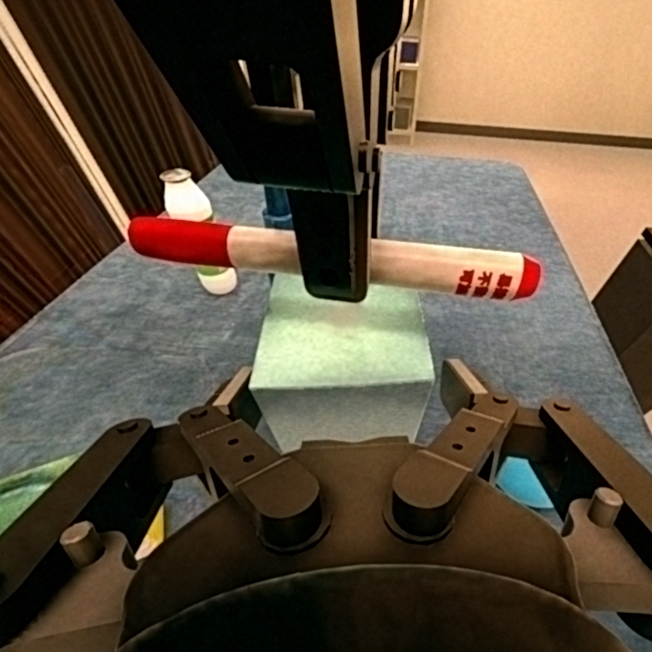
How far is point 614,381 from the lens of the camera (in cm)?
24.6

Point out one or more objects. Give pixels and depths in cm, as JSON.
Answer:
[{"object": "white marker", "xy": [523, 282], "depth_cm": 9.5}]

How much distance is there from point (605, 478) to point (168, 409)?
0.295 m

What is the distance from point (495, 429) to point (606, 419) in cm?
25.4

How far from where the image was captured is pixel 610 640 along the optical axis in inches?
0.82

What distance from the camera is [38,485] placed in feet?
0.677

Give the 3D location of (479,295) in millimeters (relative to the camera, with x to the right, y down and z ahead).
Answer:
(55, -10, 103)

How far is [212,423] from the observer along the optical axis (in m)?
0.098

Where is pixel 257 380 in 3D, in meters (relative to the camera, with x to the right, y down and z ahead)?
(-0.024, 0.023, 0.119)

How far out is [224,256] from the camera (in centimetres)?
12.2

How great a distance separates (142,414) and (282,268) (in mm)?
228

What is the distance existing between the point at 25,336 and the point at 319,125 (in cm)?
42.5

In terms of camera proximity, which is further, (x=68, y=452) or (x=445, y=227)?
(x=445, y=227)

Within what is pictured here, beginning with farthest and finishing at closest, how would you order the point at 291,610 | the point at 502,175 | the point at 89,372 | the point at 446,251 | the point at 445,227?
the point at 502,175, the point at 445,227, the point at 89,372, the point at 446,251, the point at 291,610

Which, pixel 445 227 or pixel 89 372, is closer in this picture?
pixel 89 372

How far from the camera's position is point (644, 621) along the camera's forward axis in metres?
0.043

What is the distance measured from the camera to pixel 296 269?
0.117 meters

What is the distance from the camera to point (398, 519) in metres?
0.053
